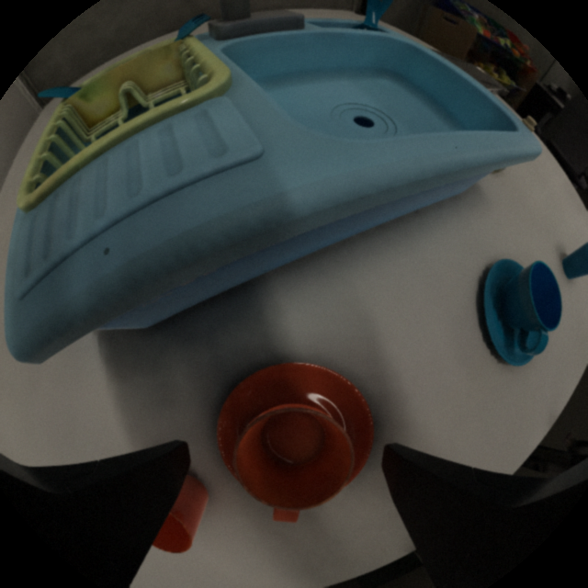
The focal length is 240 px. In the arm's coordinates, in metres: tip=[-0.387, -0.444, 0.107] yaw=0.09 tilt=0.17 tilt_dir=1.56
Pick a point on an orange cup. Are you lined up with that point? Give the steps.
Orange cup: pixel (284, 448)
Going straight down, the gripper lands at: (287, 416)
Gap right in the picture ≈ -0.002 m
Gap up in the picture ≈ -0.023 m
Picture right, in the arm's axes = (cos(yaw), sin(yaw)) = (cos(0.09), sin(0.09)) = (0.996, 0.090)
Picture up, in the arm's axes = (-sin(yaw), cos(yaw)) = (-0.090, 0.996)
Move = gap right × picture right + gap up × picture up = -0.002 × (0.996, 0.090) + (-0.023) × (-0.090, 0.996) = (0.000, -0.023) m
Goal = tip + move = (-0.387, -0.444) + (0.000, -0.023) = (-0.387, -0.467) m
Distance to move = √(0.000² + (-0.023)²) = 0.023 m
Lined up (within 0.02 m)? 0.023 ≥ 0.02, so no
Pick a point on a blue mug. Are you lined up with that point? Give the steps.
Blue mug: pixel (540, 291)
Going straight down, the gripper lands at: (287, 416)
Gap right in the picture ≈ 0.231 m
Gap up in the picture ≈ 0.076 m
Picture right, in the arm's axes = (cos(yaw), sin(yaw)) = (cos(0.09), sin(0.09)) = (0.996, 0.090)
Picture up, in the arm's axes = (-sin(yaw), cos(yaw)) = (-0.090, 0.996)
Move = gap right × picture right + gap up × picture up = 0.231 × (0.996, 0.090) + 0.076 × (-0.090, 0.996) = (0.223, 0.096) m
Goal = tip + move = (-0.387, -0.444) + (0.223, 0.096) = (-0.164, -0.348) m
Distance to move = √(0.223² + 0.096²) = 0.243 m
Lined up (within 0.02 m)? 0.243 ≥ 0.02, so no
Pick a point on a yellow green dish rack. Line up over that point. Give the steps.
Yellow green dish rack: pixel (155, 82)
Going straight down, the gripper lands at: (287, 416)
Gap right in the picture ≈ -0.126 m
Gap up in the picture ≈ 0.265 m
Picture right, in the arm's axes = (cos(yaw), sin(yaw)) = (cos(0.09), sin(0.09)) = (0.996, 0.090)
Picture up, in the arm's axes = (-sin(yaw), cos(yaw)) = (-0.090, 0.996)
Move = gap right × picture right + gap up × picture up = -0.126 × (0.996, 0.090) + 0.265 × (-0.090, 0.996) = (-0.149, 0.253) m
Goal = tip + move = (-0.387, -0.444) + (-0.149, 0.253) = (-0.536, -0.191) m
Distance to move = √((-0.149)² + 0.253²) = 0.294 m
Lined up already (within 0.02 m)? 0.294 ≥ 0.02, so no
